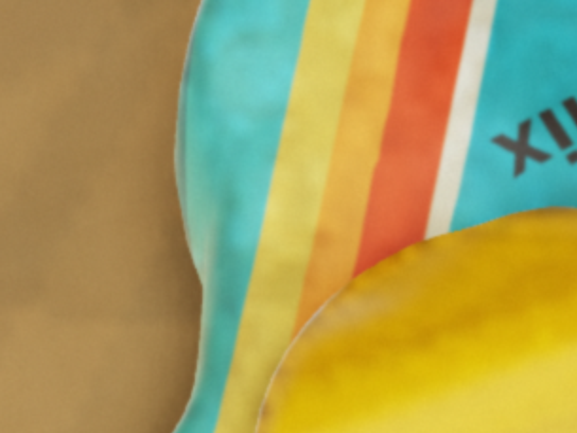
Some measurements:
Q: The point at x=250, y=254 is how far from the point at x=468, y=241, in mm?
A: 14 millimeters
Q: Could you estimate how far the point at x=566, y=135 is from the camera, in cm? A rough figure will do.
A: 10 centimeters
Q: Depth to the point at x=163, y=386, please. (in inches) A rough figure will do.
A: 5 inches
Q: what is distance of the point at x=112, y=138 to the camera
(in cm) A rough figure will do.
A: 14 centimeters
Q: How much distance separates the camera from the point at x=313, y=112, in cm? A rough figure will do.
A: 10 centimeters
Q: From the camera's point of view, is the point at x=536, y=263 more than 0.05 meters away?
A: yes
